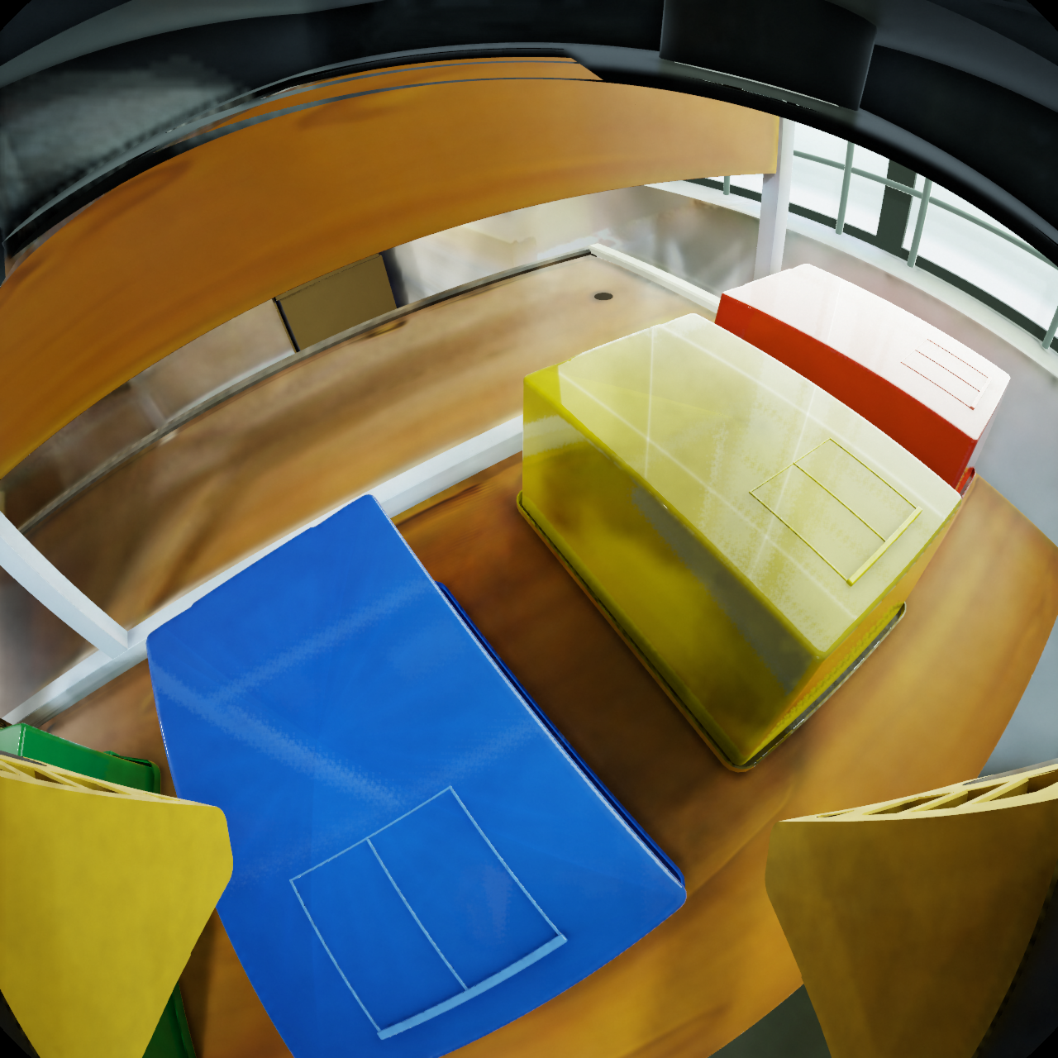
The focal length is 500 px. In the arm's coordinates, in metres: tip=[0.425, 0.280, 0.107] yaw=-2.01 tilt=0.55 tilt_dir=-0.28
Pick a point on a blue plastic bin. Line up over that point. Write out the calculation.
Blue plastic bin: pixel (431, 877)
Going straight down, the gripper lands at: (543, 868)
Offset right in the picture ~ -0.044 m
Offset up in the picture ~ -0.004 m
Picture right, in the arm's axes = (cos(yaw), sin(yaw)) = (cos(-2.01), sin(-2.01)) = (-0.425, -0.905)
Picture up, in the arm's axes = (-sin(yaw), cos(yaw)) = (0.905, -0.425)
Move = offset right * picture right + offset up * picture up = -0.044 * (-0.425, -0.905) + (-0.004) * (0.905, -0.425) = (0.015, 0.042) m
Goal = tip + move = (0.425, 0.280) + (0.015, 0.042) = (0.440, 0.322) m
Length of the move = sqrt(0.015**2 + 0.042**2) = 0.045 m
Lined up before the move (within 0.02 m)? 0.045 >= 0.02, so no
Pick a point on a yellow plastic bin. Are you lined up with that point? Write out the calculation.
Yellow plastic bin: pixel (757, 488)
Going straight down, the gripper lands at: (543, 868)
Offset right in the picture ~ 0.128 m
Offset up in the picture ~ 0.186 m
Picture right, in the arm's axes = (cos(yaw), sin(yaw)) = (cos(-2.01), sin(-2.01)) = (-0.425, -0.905)
Picture up, in the arm's axes = (-sin(yaw), cos(yaw)) = (0.905, -0.425)
Move = offset right * picture right + offset up * picture up = 0.128 * (-0.425, -0.905) + 0.186 * (0.905, -0.425) = (0.114, -0.195) m
Goal = tip + move = (0.425, 0.280) + (0.114, -0.195) = (0.539, 0.085) m
Length of the move = sqrt(0.114**2 + (-0.195)**2) = 0.226 m
Lined up (within 0.02 m)? 0.226 >= 0.02, so no
